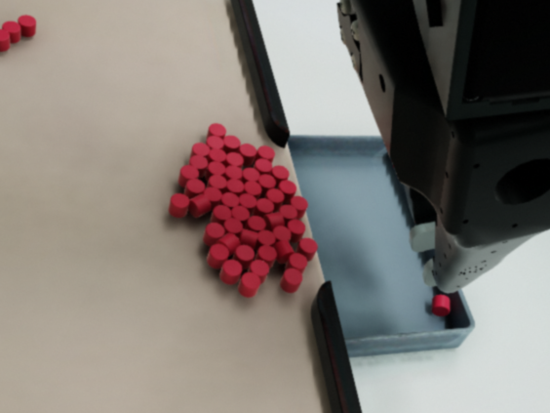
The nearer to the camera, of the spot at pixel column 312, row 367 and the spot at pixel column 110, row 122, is the spot at pixel column 312, row 367.
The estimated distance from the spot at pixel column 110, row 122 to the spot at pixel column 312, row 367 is 104 millimetres.
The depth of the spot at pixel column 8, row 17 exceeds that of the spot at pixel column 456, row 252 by 93 millimetres.
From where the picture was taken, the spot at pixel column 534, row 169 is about 192 millimetres away.
